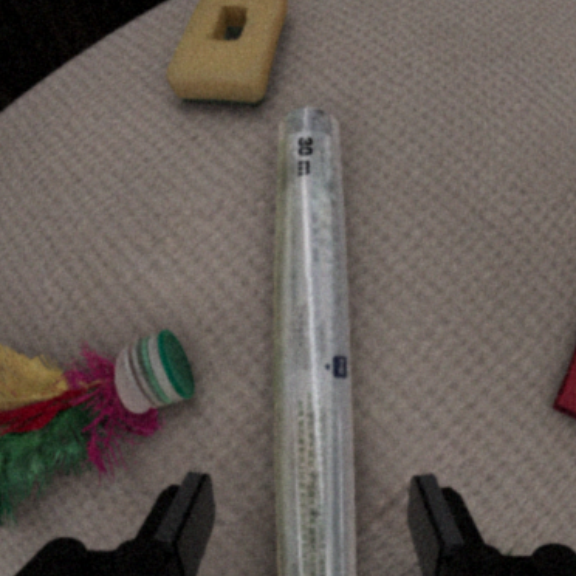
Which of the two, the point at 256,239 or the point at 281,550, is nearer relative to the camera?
the point at 281,550

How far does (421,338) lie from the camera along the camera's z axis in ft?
0.778

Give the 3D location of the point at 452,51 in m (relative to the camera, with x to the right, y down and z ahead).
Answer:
(0.130, -0.182, 0.286)

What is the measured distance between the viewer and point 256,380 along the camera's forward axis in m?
0.239

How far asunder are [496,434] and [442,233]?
0.413ft

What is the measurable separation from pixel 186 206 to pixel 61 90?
0.578 feet

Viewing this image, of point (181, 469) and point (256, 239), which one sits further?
point (256, 239)

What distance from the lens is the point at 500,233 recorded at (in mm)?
248

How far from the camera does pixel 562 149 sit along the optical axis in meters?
0.258

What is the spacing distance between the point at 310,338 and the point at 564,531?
20.1 cm

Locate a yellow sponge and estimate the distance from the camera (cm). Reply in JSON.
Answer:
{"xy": [217, 58], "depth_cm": 25.8}

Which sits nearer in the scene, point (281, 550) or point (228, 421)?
point (281, 550)

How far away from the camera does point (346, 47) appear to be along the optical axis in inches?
11.58

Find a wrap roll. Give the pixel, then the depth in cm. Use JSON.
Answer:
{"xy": [308, 466], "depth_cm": 18.8}

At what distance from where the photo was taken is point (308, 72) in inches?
11.42

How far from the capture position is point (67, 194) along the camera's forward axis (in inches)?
11.00

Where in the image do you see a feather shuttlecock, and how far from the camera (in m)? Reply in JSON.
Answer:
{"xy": [158, 377], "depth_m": 0.205}

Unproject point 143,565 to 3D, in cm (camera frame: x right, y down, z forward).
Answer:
(-3.5, 6.9, 8.7)

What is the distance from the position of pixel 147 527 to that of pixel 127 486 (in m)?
0.141

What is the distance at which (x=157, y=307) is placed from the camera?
0.254 metres
